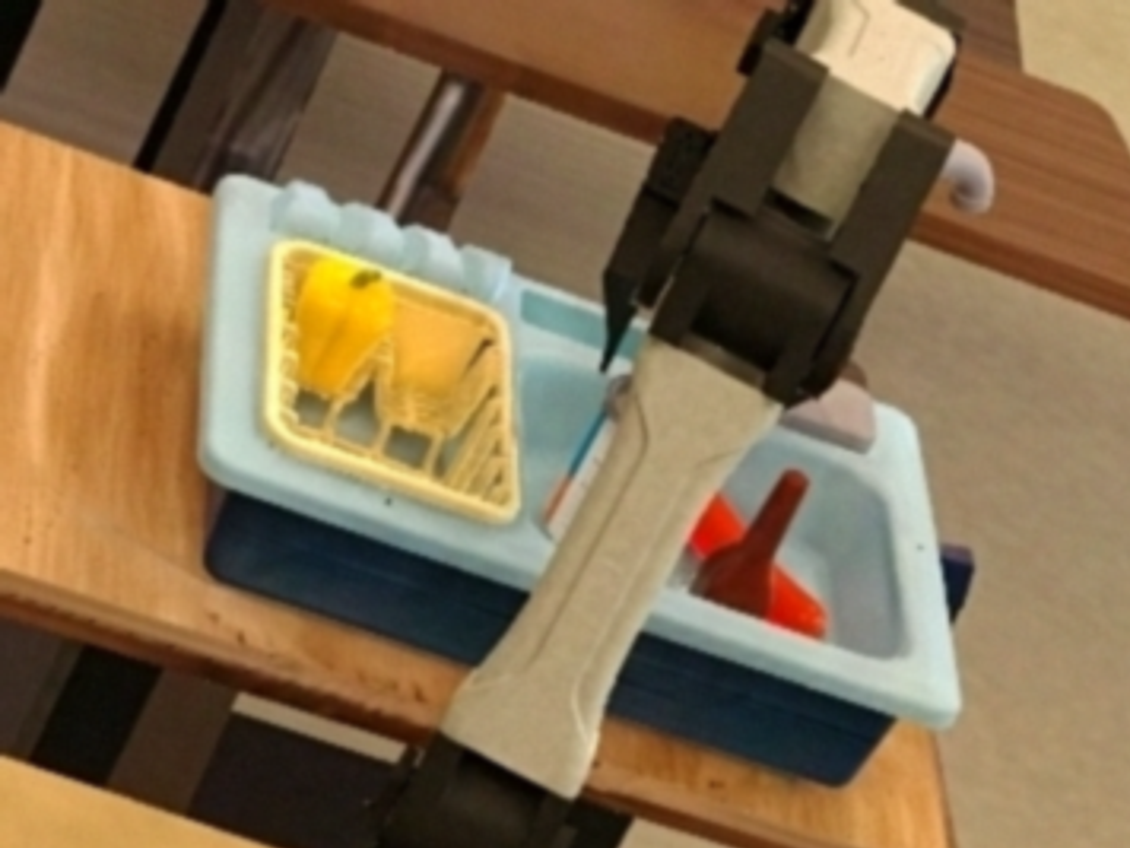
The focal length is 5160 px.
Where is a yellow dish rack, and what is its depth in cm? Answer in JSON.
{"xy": [426, 344], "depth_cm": 259.0}
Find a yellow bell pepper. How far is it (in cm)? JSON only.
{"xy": [363, 316], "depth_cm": 251.4}
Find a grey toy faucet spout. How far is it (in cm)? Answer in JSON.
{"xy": [972, 173], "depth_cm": 265.2}
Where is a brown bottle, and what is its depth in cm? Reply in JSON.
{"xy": [731, 579], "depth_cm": 254.2}
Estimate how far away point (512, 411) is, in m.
2.543
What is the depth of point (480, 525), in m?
2.461
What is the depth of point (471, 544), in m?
2.444
